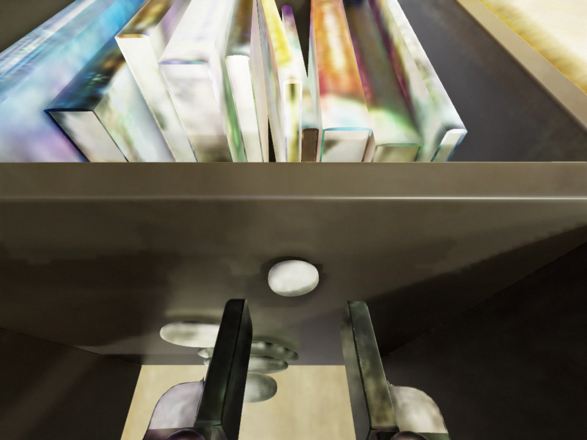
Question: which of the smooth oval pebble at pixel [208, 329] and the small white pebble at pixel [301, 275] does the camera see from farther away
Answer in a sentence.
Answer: The farther one is the smooth oval pebble.

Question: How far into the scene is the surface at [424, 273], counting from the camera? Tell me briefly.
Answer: Maybe 12.2 centimetres.

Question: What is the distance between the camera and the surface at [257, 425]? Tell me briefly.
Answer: Maybe 37.1 centimetres.

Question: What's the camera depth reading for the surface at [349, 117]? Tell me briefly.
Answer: About 16.4 centimetres from the camera.

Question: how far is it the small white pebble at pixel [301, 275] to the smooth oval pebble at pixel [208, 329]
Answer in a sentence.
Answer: It's about 10.9 centimetres.

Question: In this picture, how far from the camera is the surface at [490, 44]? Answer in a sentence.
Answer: Its depth is about 14.5 centimetres.

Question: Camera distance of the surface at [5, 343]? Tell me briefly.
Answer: Close to 20.9 centimetres.

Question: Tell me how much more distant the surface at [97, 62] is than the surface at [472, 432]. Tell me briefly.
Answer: Roughly 4.1 centimetres farther from the camera.

